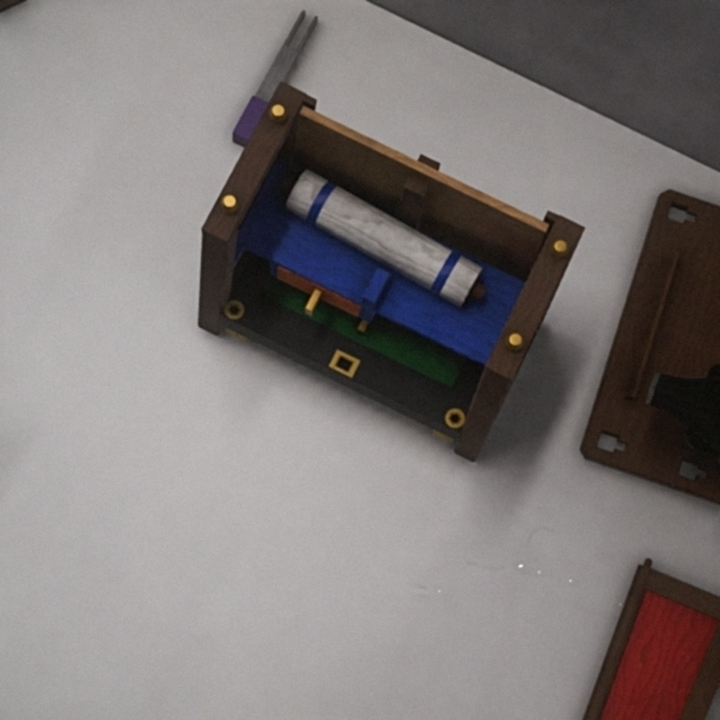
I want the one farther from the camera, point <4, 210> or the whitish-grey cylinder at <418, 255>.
Point <4, 210>.

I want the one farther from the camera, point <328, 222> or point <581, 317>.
Point <581, 317>.

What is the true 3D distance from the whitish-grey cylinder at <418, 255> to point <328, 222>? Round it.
5cm.

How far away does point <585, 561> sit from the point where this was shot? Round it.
101cm.

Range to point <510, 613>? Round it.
101cm.

